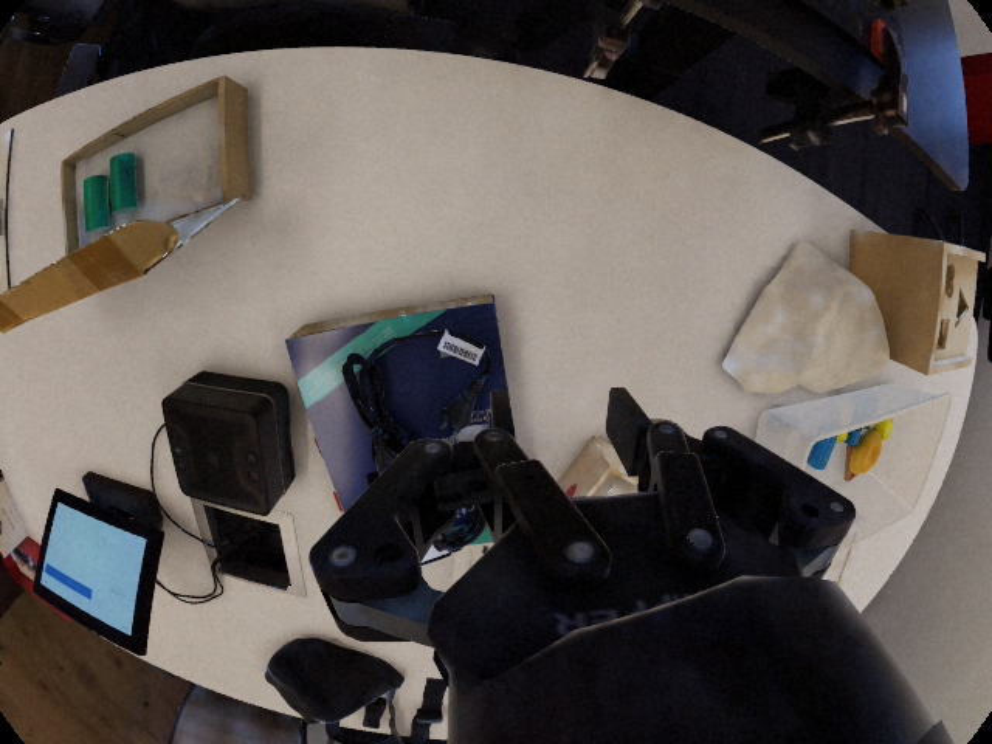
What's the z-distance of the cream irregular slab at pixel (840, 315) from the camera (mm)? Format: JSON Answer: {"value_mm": 331}
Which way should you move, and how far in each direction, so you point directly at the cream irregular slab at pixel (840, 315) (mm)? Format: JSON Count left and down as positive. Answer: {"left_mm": -345, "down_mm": -16}
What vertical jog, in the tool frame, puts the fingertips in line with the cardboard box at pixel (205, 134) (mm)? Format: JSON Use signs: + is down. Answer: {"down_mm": -190}
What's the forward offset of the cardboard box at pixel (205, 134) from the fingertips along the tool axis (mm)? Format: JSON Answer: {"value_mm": 194}
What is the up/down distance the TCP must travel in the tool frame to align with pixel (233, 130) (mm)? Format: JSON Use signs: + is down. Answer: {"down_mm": -181}
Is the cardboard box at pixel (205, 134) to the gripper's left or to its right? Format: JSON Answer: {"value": "left"}
